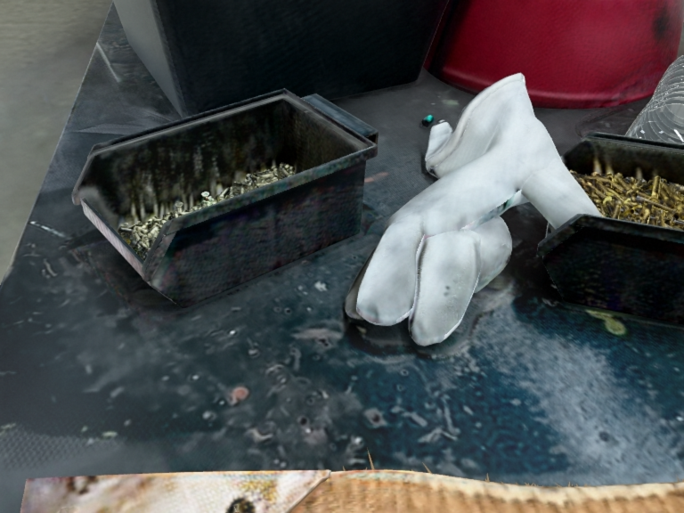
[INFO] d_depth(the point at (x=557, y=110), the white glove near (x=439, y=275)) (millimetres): 237
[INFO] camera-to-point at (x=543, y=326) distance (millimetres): 469
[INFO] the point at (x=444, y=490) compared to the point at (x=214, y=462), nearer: point at (x=444, y=490)
